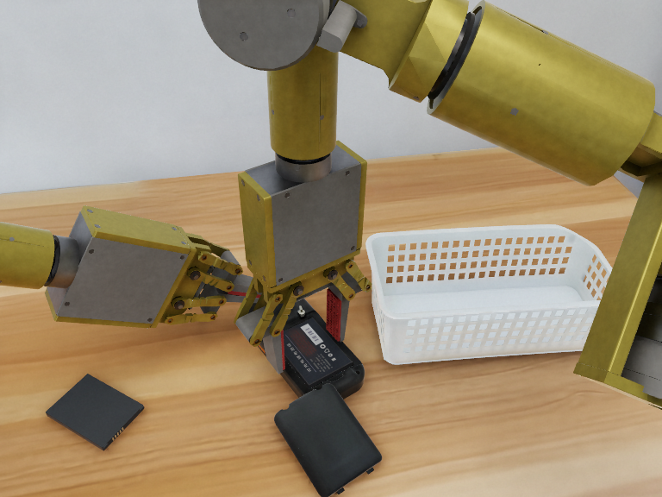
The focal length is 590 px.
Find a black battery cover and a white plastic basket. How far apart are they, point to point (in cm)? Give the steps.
Black battery cover: pixel (324, 430), depth ≈ 53.4 cm
White plastic basket: pixel (515, 310), depth ≈ 56.3 cm
Difference in the image plane ≈ 20.9 cm
Depth difference = 56.3 - 53.4 = 2.9 cm
Total distance = sqrt(difference in the image plane^2 + depth difference^2) = sqrt(20.9^2 + 2.9^2) = 21.1 cm
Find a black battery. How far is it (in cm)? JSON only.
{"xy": [299, 345], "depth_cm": 61.0}
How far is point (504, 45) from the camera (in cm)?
30.2
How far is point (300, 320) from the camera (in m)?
0.64
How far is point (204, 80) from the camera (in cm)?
78.8
